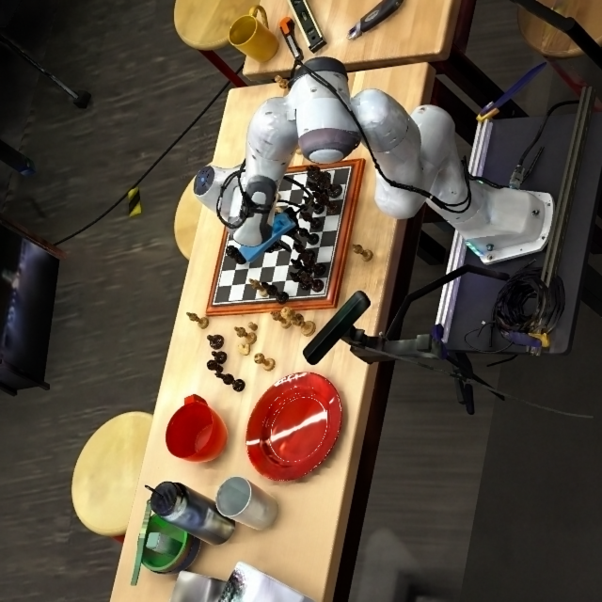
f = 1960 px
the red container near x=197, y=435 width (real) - 0.14 metres
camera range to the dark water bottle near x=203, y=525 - 4.31 metres
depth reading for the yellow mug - 4.84 metres
